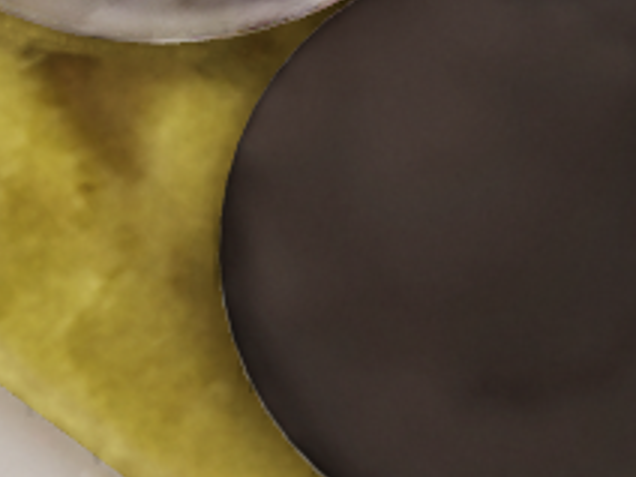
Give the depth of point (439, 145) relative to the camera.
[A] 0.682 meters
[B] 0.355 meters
[A] 0.682 meters

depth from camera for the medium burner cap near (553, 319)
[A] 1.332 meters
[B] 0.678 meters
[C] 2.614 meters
[B] 0.678 meters

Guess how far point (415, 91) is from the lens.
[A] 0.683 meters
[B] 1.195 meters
[A] 0.683 meters

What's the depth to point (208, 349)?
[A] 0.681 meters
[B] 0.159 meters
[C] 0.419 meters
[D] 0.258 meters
[A] 0.681 meters

